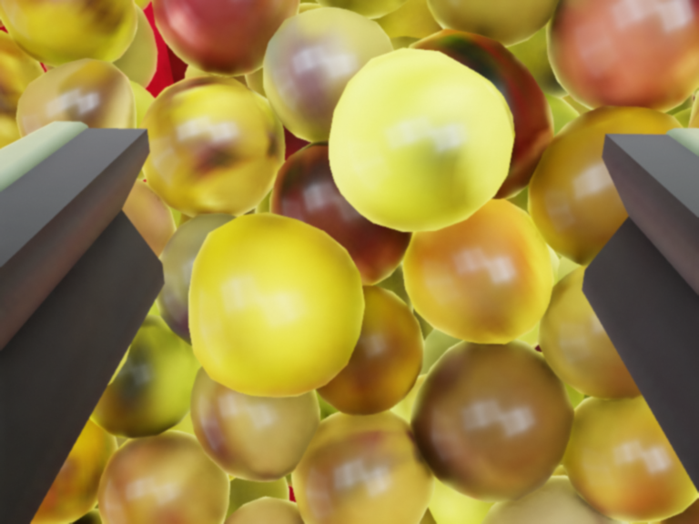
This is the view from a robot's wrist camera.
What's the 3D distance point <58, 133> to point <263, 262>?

approximately 57 mm

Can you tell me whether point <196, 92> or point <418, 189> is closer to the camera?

point <418, 189>

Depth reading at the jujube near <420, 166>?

approximately 127 mm

